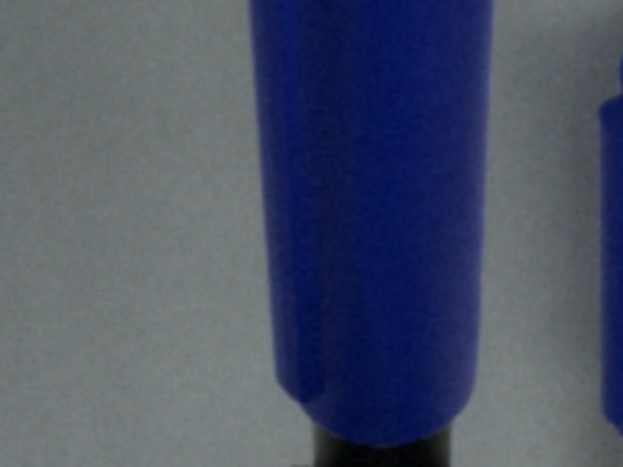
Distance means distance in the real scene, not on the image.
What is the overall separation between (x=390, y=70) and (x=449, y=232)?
0.041 ft

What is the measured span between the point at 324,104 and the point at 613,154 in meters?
0.052

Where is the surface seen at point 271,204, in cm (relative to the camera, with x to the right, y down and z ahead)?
(-0.2, -0.2, 8.4)

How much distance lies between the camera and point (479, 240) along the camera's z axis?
0.089 meters

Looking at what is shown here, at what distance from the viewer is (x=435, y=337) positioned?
0.091 metres

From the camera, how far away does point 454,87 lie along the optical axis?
0.257ft

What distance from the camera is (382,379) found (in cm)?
9.2

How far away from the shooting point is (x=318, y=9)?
75 millimetres

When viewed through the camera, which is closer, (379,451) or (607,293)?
(379,451)

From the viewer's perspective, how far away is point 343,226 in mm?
84

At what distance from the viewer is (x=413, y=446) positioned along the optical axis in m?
0.100

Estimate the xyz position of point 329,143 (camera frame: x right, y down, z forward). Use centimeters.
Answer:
(0.1, -0.5, 8.0)

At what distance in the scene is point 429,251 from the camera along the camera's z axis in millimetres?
85

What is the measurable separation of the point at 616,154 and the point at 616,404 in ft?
0.105

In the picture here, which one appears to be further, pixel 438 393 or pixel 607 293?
pixel 607 293

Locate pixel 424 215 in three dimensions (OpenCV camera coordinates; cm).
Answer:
(0.6, -0.1, 8.3)

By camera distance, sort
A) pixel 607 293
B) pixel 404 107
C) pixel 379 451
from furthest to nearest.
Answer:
pixel 607 293 → pixel 379 451 → pixel 404 107

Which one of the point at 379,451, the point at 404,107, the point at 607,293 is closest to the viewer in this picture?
the point at 404,107

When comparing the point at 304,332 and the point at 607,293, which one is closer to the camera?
the point at 304,332

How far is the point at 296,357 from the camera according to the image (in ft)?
0.301

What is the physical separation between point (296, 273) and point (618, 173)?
4.8 centimetres
